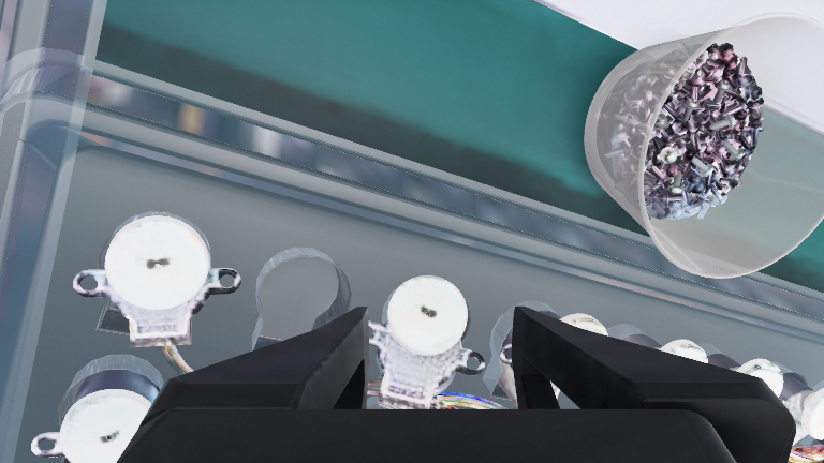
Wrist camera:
how far is point (x=578, y=6) away from the gripper tips
A rough figure will do. Say it as you would aloud. -> Eleven centimetres
Along the gripper's pointing direction, how far is the fingertip plane from the stepper motor located at (x=430, y=344)? A rough figure will do. Say it as you would aloud. -> One centimetre
Forward distance along the gripper's pointing direction, fingertips to point (x=735, y=363)? A rough figure will do. Say it as you would aloud. -> Six centimetres
Point (x=735, y=363) is to the right of the end effector, true? -> Yes
How should I move, left or right, to get my gripper in line with point (x=802, y=450)? -> Right
What's the along-axis gap between the gripper tips and point (x=802, y=450)? A rough figure will do. Say it as you would aloud. -> Seven centimetres
Could you tell me the side and height adjustment to line the gripper up with the stepper motor located at (x=430, y=344)? A rough figure will do. Say it as you would aloud. -> Zero centimetres left / one centimetre down
